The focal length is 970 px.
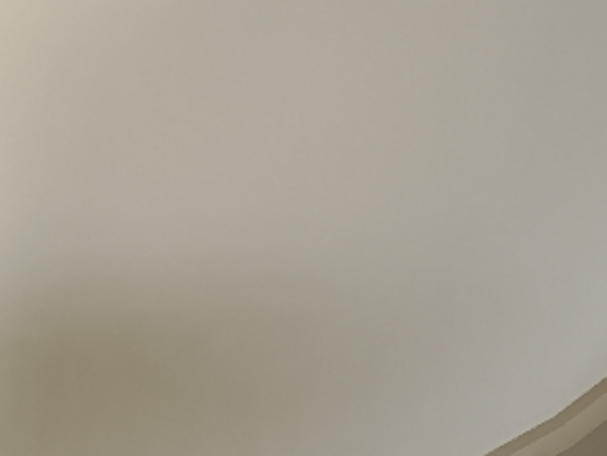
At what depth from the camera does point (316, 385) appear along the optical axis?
4.1cm

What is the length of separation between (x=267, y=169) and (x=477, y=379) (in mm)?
12

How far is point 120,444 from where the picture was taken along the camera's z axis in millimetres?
40

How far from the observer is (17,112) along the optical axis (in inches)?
1.52

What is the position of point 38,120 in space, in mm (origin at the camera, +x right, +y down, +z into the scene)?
(-11, -4, 39)

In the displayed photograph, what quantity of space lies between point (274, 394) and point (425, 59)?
15mm

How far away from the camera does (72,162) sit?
3.9 cm

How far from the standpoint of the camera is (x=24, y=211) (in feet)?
0.128

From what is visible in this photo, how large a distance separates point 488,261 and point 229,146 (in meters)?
0.012

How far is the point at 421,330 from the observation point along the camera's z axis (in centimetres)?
4.1

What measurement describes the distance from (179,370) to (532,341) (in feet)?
0.048

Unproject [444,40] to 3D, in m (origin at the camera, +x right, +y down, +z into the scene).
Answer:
(0.006, -0.008, 0.041)

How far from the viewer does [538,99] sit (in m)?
0.041

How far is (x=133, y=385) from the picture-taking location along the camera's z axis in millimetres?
40

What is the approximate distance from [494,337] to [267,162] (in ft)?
0.039

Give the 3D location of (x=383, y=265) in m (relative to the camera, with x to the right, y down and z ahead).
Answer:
(0.003, 0.002, 0.041)

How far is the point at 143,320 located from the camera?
0.131 ft
